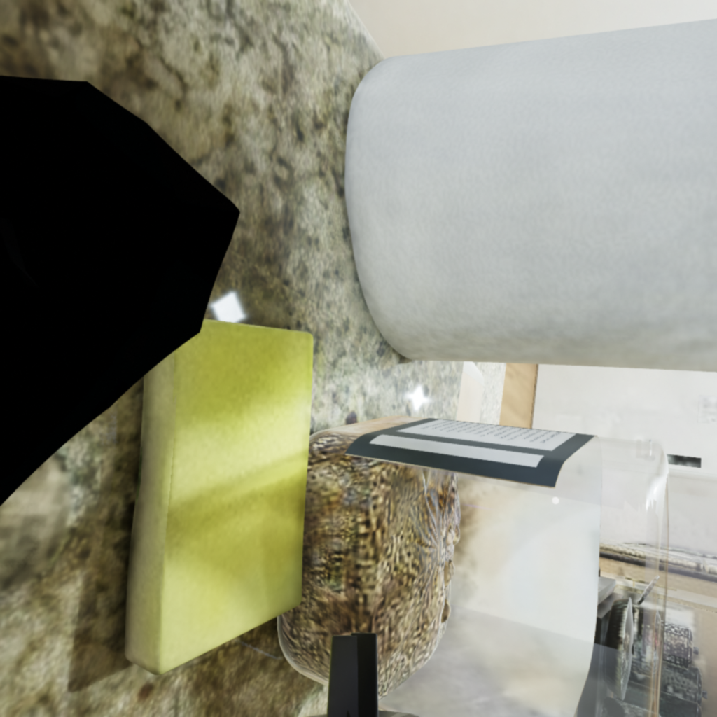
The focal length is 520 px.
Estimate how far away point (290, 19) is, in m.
0.231
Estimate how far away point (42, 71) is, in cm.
14.5
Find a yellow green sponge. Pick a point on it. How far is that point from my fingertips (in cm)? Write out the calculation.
Where the fingertips would meet: pixel (354, 673), depth ≈ 13.6 cm
Yellow green sponge: pixel (199, 403), depth ≈ 17.5 cm
Forward = object depth − fingertip depth = 17.5 − 13.6 = 3.9 cm
Right of the fingertips ≈ -5.2 cm
Down from the fingertips ≈ -6.7 cm
Total distance = √(forward² + right² + down²) = √(3.9² + (-5.2)² + (-6.7)²) = 9.3 cm
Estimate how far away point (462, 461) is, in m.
0.199
